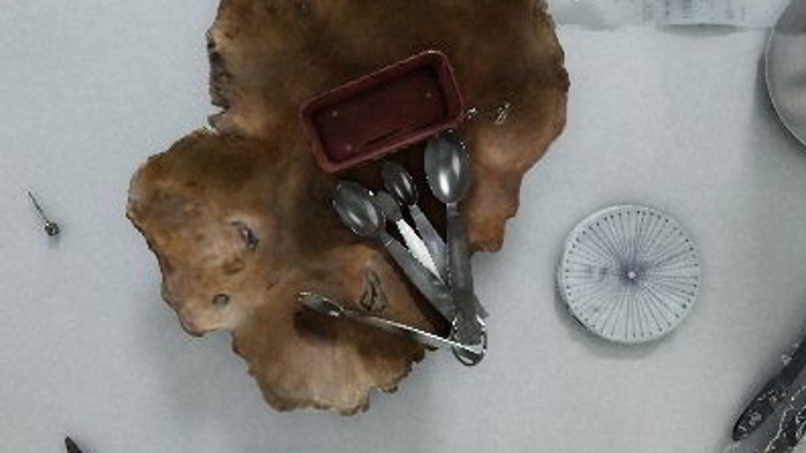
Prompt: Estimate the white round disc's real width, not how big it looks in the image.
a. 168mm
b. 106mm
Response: b. 106mm

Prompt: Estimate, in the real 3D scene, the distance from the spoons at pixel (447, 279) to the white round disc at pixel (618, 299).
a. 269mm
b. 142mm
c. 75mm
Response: b. 142mm

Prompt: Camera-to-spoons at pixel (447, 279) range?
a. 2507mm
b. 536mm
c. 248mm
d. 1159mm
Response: c. 248mm

